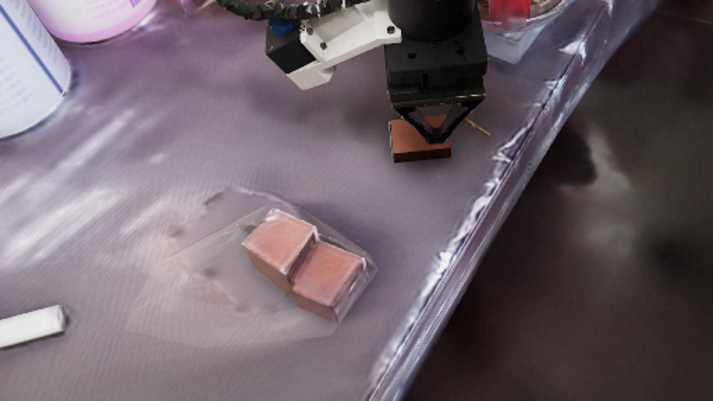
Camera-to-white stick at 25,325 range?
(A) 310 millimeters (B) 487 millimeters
B
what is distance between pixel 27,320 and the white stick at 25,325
3 millimeters
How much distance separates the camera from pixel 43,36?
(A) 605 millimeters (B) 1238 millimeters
A
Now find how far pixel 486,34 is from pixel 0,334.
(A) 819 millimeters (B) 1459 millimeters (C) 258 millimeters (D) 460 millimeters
D
